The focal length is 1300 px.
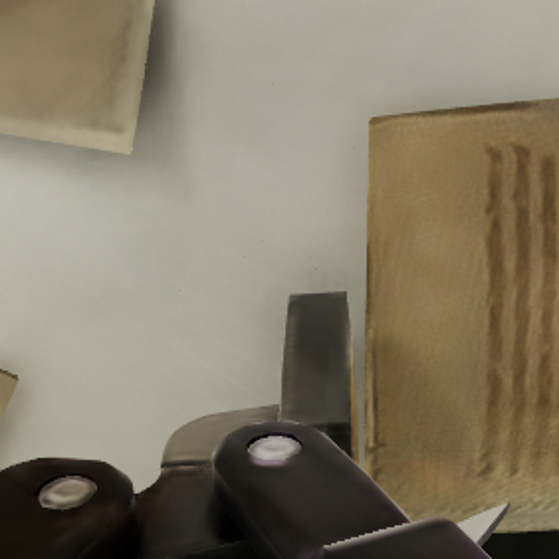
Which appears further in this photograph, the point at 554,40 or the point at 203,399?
the point at 203,399

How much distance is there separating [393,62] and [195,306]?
44 millimetres

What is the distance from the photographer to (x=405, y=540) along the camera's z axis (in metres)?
0.10

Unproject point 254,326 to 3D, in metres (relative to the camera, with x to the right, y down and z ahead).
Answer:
(-0.003, 0.006, 0.182)

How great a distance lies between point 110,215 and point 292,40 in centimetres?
3.4

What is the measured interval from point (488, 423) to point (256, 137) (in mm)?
52

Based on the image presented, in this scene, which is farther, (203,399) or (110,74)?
(203,399)

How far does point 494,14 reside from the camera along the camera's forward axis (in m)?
0.17

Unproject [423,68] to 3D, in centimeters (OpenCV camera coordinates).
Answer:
(1.9, -2.7, 16.8)

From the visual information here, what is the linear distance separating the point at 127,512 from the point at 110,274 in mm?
70

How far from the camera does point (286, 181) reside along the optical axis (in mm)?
174

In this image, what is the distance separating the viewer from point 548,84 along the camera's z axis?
16.8 centimetres

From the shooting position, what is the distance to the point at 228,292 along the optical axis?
18.0 centimetres

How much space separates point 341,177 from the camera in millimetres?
173

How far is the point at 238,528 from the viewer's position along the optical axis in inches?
4.52

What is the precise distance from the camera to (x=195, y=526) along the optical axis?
11.8 cm
